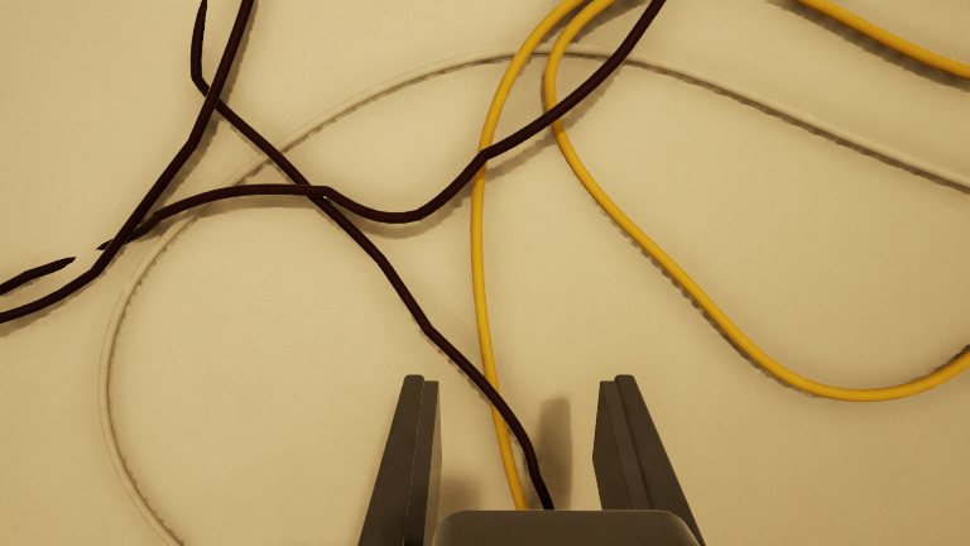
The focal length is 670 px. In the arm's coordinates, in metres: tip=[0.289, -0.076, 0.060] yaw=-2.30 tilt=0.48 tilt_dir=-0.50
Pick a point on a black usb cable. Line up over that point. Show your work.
Black usb cable: pixel (541, 121)
Spot straight below the gripper: (529, 378)
Gap right in the picture ≈ 0.004 m
Gap up in the picture ≈ 0.069 m
Picture right, in the arm's axes = (cos(yaw), sin(yaw)) = (cos(-2.30), sin(-2.30)) = (-0.666, -0.746)
Picture up, in the arm's axes = (-sin(yaw), cos(yaw)) = (0.746, -0.666)
Move = gap right × picture right + gap up × picture up = 0.004 × (-0.666, -0.746) + 0.069 × (0.746, -0.666) = (0.049, -0.049) m
Goal = tip + move = (0.289, -0.076) + (0.049, -0.049) = (0.338, -0.125) m
Distance to move = √(0.049² + (-0.049)²) = 0.069 m
Lined up already (within 0.02 m)? 0.069 ≥ 0.02, so no
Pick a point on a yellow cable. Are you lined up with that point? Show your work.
Yellow cable: pixel (479, 278)
Spot straight below the gripper: (529, 378)
Gap right in the picture ≈ -0.014 m
Gap up in the picture ≈ 0.029 m
Picture right, in the arm's axes = (cos(yaw), sin(yaw)) = (cos(-2.30), sin(-2.30)) = (-0.666, -0.746)
Picture up, in the arm's axes = (-sin(yaw), cos(yaw)) = (0.746, -0.666)
Move = gap right × picture right + gap up × picture up = -0.014 × (-0.666, -0.746) + 0.029 × (0.746, -0.666) = (0.031, -0.009) m
Goal = tip + move = (0.289, -0.076) + (0.031, -0.009) = (0.320, -0.085) m
Distance to move = √(0.031² + (-0.009)²) = 0.032 m
Lined up (within 0.02 m)? 0.032 ≥ 0.02, so no
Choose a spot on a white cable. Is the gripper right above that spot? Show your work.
White cable: pixel (101, 393)
Spot straight below the gripper: (529, 378)
Gap right in the picture ≈ -0.129 m
Gap up in the picture ≈ -0.007 m
Picture right, in the arm's axes = (cos(yaw), sin(yaw)) = (cos(-2.30), sin(-2.30)) = (-0.666, -0.746)
Picture up, in the arm's axes = (-sin(yaw), cos(yaw)) = (0.746, -0.666)
Move = gap right × picture right + gap up × picture up = -0.129 × (-0.666, -0.746) + (-0.007) × (0.746, -0.666) = (0.081, 0.101) m
Goal = tip + move = (0.289, -0.076) + (0.081, 0.101) = (0.370, 0.025) m
Distance to move = √(0.081² + 0.101²) = 0.129 m
Lined up (within 0.02 m)? 0.129 ≥ 0.02, so no
